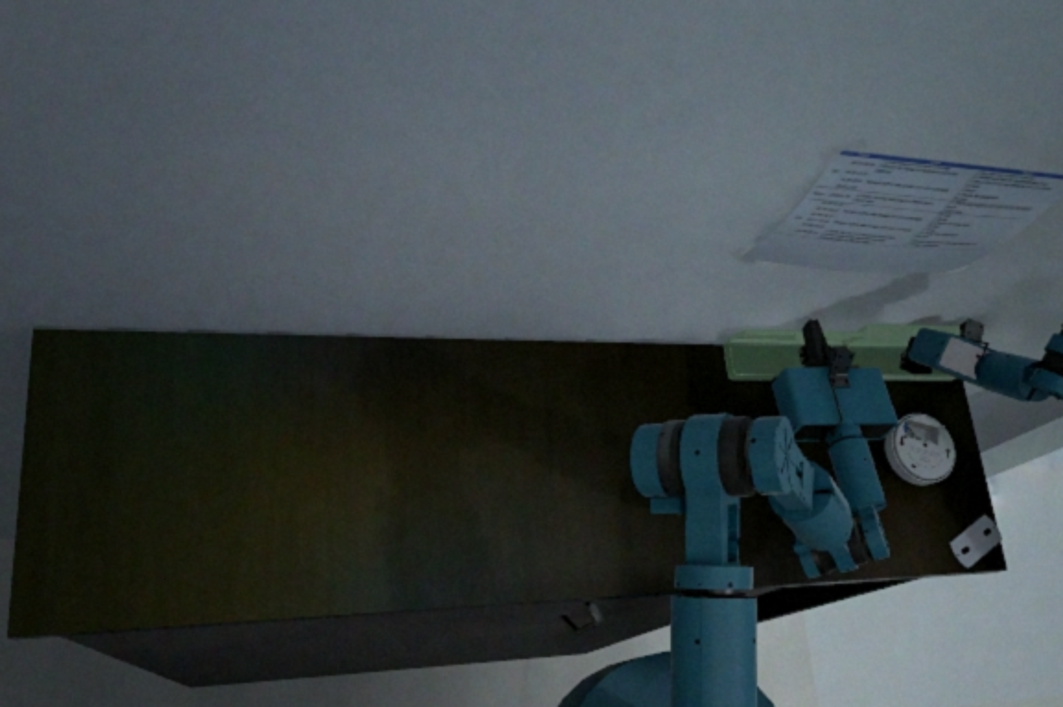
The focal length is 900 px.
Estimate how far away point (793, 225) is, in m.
0.967
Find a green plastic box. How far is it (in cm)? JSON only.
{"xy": [743, 358], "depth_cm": 127.3}
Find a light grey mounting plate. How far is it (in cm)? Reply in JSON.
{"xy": [969, 536], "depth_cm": 128.2}
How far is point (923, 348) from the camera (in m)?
1.185
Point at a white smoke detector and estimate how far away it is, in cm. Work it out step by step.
Location: (933, 463)
Edge pixels: (904, 418), (936, 481)
Span in the image = √((936 − 904)² + (481 − 418)²) = 71 px
Physical span ≈ 9.9 cm
Depth = focal length × physical span / span in the image = 900 × 9.9 / 71 = 125.5 cm
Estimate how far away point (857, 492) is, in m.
1.086
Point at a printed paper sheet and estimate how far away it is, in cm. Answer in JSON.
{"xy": [929, 231], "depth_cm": 100.1}
